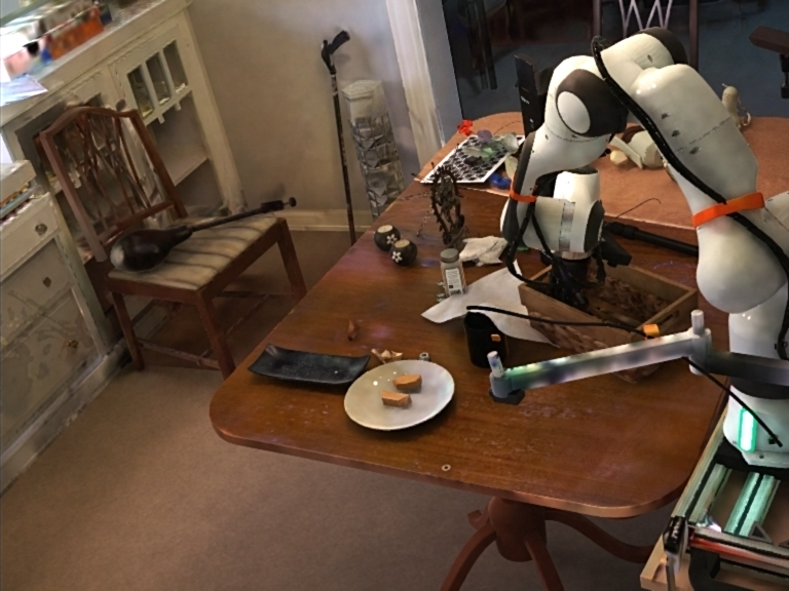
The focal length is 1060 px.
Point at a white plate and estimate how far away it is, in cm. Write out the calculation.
Location: (441, 385)
Edges: (345, 408), (454, 381)
Apparent size = √((454 − 345)² + (408 − 381)²) = 112 px
Physical size ≈ 21.9 cm
Depth = focal length × physical size / apparent size = 1060 × 21.9 / 112 = 207.3 cm
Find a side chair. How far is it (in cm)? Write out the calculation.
Location: (216, 254)
Edges: (124, 336), (301, 274)
Apparent size = √((301 − 124)² + (336 − 274)²) = 188 px
Physical size ≈ 66.7 cm
Depth = focal length × physical size / apparent size = 1060 × 66.7 / 188 = 376.1 cm
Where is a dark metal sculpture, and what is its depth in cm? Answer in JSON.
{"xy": [456, 233], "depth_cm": 254.4}
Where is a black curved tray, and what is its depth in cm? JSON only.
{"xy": [280, 359], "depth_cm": 228.0}
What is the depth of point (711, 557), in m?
1.546
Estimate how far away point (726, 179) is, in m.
1.480
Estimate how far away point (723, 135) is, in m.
1.479
